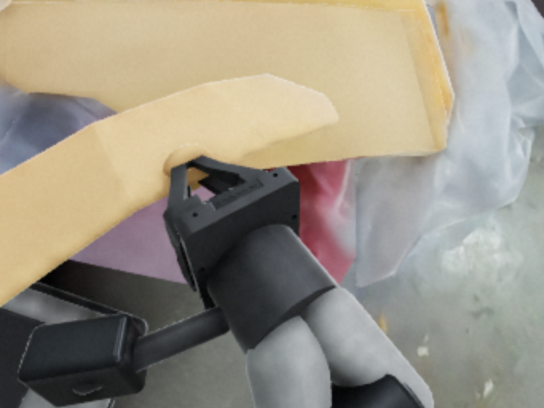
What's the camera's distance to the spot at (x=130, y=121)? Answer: 31.7 centimeters
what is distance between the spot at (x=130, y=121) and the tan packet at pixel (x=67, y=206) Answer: 8.7 centimeters
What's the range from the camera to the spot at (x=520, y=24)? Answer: 61.8 centimeters
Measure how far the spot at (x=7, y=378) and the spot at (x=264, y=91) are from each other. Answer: 75.0 centimeters
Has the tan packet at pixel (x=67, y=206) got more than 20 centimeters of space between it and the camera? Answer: Yes
